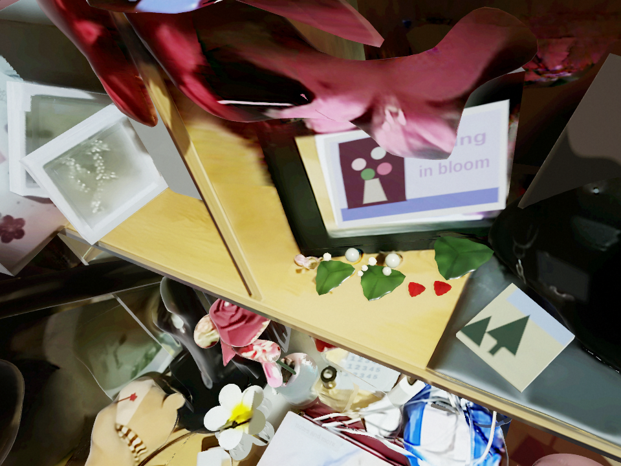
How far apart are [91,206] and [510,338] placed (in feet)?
1.11

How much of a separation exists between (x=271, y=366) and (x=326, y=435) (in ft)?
0.37

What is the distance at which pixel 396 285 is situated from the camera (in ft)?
0.88

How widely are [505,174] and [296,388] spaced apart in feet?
1.38

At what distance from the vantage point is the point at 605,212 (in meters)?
0.20

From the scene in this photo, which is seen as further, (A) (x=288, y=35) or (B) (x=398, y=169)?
(B) (x=398, y=169)

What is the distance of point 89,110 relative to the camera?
14.95 inches

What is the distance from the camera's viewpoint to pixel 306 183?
0.855 feet

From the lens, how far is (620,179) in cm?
19.1

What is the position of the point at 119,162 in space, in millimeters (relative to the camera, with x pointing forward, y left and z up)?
(374, 168, 63)

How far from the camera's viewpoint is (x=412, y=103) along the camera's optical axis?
198mm

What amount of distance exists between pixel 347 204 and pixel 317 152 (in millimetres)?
45

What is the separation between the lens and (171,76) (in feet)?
0.58

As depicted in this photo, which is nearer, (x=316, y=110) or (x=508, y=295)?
(x=316, y=110)

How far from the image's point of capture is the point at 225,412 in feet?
1.88

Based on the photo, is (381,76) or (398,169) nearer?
(381,76)

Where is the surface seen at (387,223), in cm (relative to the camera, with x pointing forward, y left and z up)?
(28.3, -5.0, 0.6)

